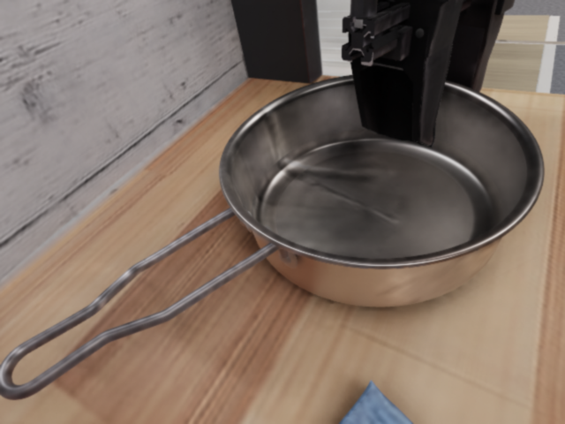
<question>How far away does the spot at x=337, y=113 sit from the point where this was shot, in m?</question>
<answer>~0.155 meters.</answer>
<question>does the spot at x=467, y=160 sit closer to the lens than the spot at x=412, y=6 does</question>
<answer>No.</answer>
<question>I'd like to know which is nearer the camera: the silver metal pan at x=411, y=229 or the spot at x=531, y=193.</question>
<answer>The spot at x=531, y=193.</answer>
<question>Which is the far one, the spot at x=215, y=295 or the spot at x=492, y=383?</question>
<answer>The spot at x=215, y=295.</answer>
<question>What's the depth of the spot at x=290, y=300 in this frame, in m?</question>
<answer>~0.113 meters.</answer>
